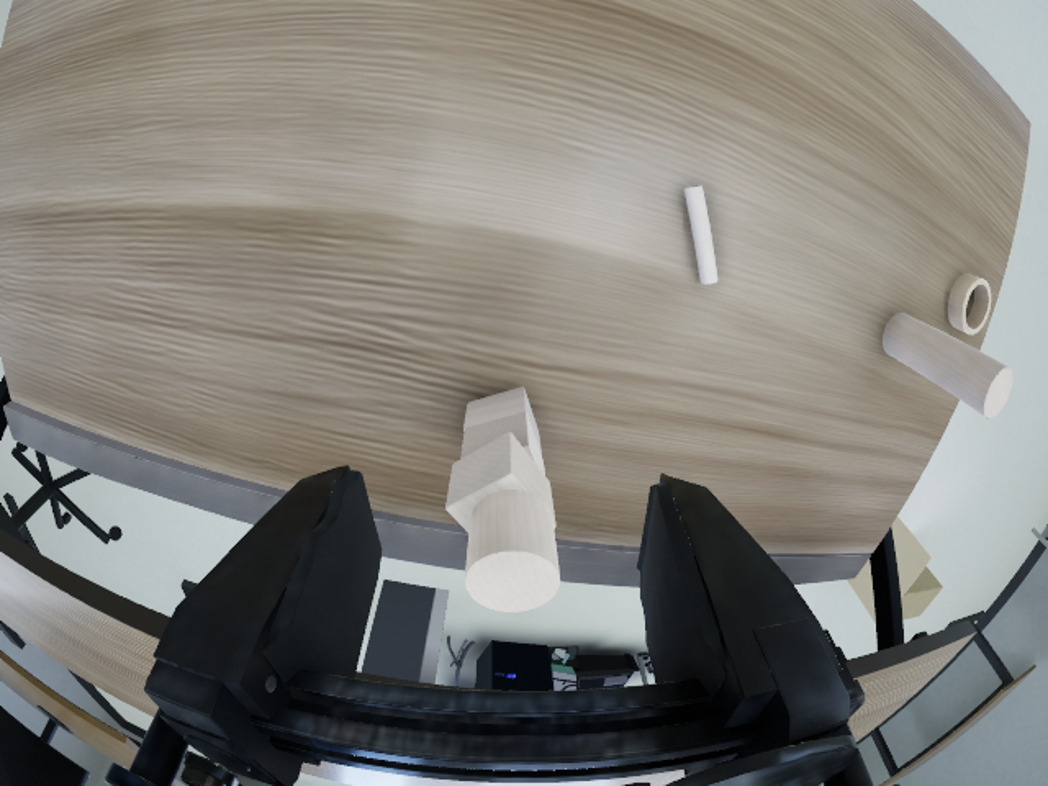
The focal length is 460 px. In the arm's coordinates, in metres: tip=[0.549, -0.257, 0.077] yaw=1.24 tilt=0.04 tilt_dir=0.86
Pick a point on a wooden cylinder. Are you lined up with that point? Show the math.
Wooden cylinder: at (521, 537)
Going straight down, the gripper lands at: (505, 315)
Offset right in the image ≈ 0.003 m
Offset up in the image ≈ -0.035 m
Image right, in the arm's axes = (cos(yaw), sin(yaw)) = (cos(1.24), sin(1.24)) = (0.325, 0.946)
Image up, in the arm's axes = (-sin(yaw), cos(yaw)) = (-0.946, 0.325)
Move = offset right × image right + offset up × image up = 0.003 × (0.325, 0.946) + (-0.035) × (-0.946, 0.325) = (0.034, -0.009) m
New position = tip + move = (0.549, -0.257) + (0.034, -0.009) = (0.583, -0.266) m
Length of the move = √(0.034² + (-0.009)²) = 0.035 m
Lined up (within 0.02 m)? 0.035 ≥ 0.02, so no
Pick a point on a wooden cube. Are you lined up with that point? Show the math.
Wooden cube: at (472, 487)
Going straight down, the gripper lands at: (505, 315)
Offset right in the image ≈ -0.013 m
Offset up in the image ≈ -0.037 m
Image right, in the arm's axes = (cos(yaw), sin(yaw)) = (cos(1.24), sin(1.24)) = (0.325, 0.946)
Image up, in the arm's axes = (-sin(yaw), cos(yaw)) = (-0.946, 0.325)
Move = offset right × image right + offset up × image up = -0.013 × (0.325, 0.946) + (-0.037) × (-0.946, 0.325) = (0.031, -0.024) m
New position = tip + move = (0.549, -0.257) + (0.031, -0.024) = (0.580, -0.281) m
Length of the move = √(0.031² + (-0.024)²) = 0.039 m
Lined up (within 0.02 m)? 0.039 ≥ 0.02, so no
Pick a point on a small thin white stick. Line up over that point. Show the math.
Small thin white stick: at (704, 252)
Going straight down, the gripper lands at: (505, 315)
Offset right in the image ≈ 0.094 m
Offset up in the image ≈ 0.035 m
Image right, in the arm's axes = (cos(yaw), sin(yaw)) = (cos(1.24), sin(1.24)) = (0.325, 0.946)
Image up, in the arm's axes = (-sin(yaw), cos(yaw)) = (-0.946, 0.325)
Move = offset right × image right + offset up × image up = 0.094 × (0.325, 0.946) + 0.035 × (-0.946, 0.325) = (-0.003, 0.100) m
New position = tip + move = (0.549, -0.257) + (-0.003, 0.100) = (0.546, -0.157) m
Length of the move = √((-0.003)² + 0.100²) = 0.100 m
Already lined up (within 0.02 m)? 0.100 ≥ 0.02, so no
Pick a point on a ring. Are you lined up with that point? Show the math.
Ring: at (955, 302)
Going straight down, the gripper lands at: (505, 315)
Offset right in the image ≈ 0.302 m
Offset up in the image ≈ 0.026 m
Image right, in the arm's axes = (cos(yaw), sin(yaw)) = (cos(1.24), sin(1.24)) = (0.325, 0.946)
Image up, in the arm's axes = (-sin(yaw), cos(yaw)) = (-0.946, 0.325)
Move = offset right × image right + offset up × image up = 0.302 × (0.325, 0.946) + 0.026 × (-0.946, 0.325) = (0.074, 0.294) m
New position = tip + move = (0.549, -0.257) + (0.074, 0.294) = (0.623, 0.037) m
Length of the move = √(0.074² + 0.294²) = 0.303 m
Lined up (within 0.02 m)? 0.303 ≥ 0.02, so no
